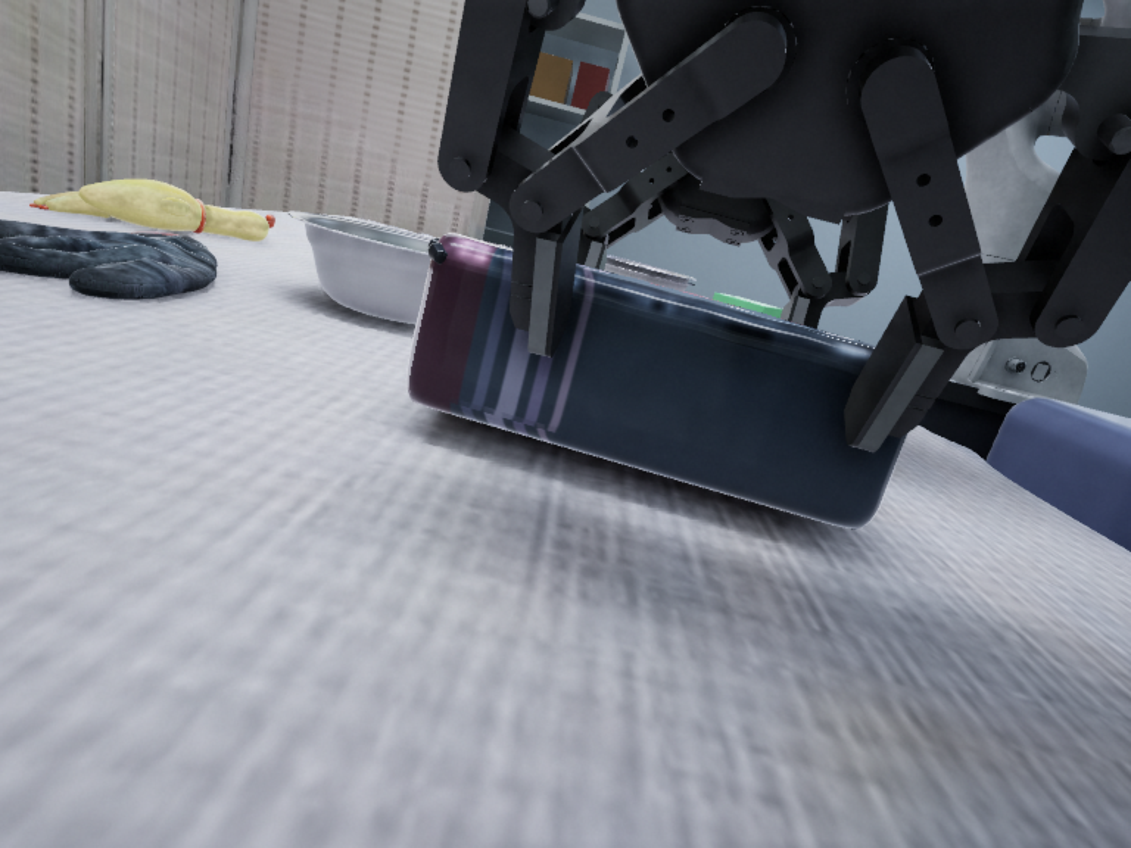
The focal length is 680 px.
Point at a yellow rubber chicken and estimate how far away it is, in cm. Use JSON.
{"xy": [170, 206], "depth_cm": 50.2}
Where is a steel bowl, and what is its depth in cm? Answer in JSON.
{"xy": [374, 253], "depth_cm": 35.7}
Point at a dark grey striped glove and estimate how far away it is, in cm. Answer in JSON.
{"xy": [99, 274], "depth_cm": 28.4}
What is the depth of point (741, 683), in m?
0.13
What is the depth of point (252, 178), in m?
1.30
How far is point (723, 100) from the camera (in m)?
0.13
